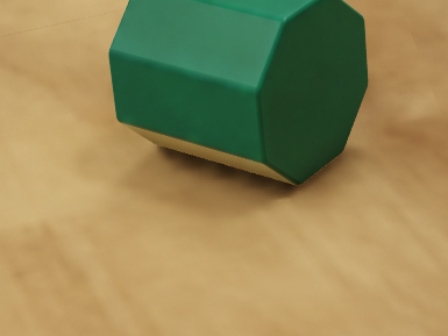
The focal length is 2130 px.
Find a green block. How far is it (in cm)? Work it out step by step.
Pixel: (248, 95)
Opposite edges: (117, 30), (361, 101)
Size in the image = √((361 − 117)² + (101 − 30)²) = 254 px
Physical size ≈ 5.2 cm
Distance = focal length × physical size / size in the image = 2130 × 5.2 / 254 = 43.6 cm
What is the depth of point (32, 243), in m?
0.415
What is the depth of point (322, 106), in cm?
42.5
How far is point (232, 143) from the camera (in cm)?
41.5
